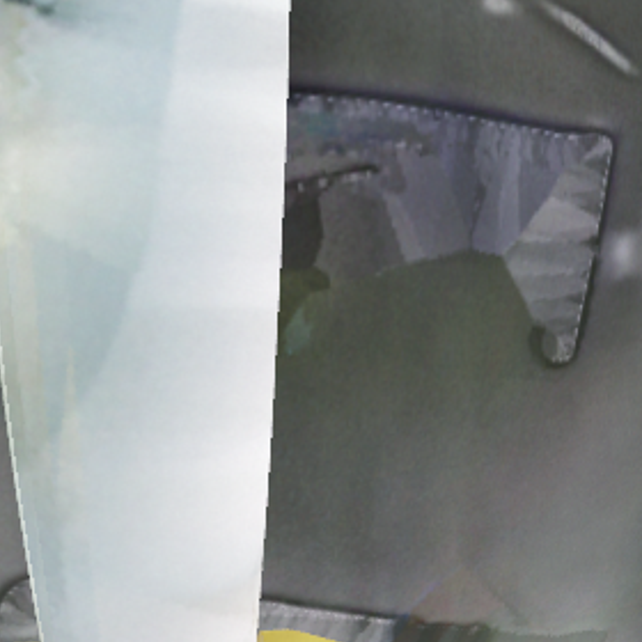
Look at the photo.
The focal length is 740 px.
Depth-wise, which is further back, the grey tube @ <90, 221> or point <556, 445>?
point <556, 445>
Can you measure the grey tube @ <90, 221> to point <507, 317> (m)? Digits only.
0.095
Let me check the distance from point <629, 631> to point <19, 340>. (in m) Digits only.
0.207
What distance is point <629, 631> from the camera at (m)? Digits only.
0.204
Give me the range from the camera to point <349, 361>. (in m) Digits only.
0.131
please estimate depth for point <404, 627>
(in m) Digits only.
0.160
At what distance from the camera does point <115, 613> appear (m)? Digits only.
0.073
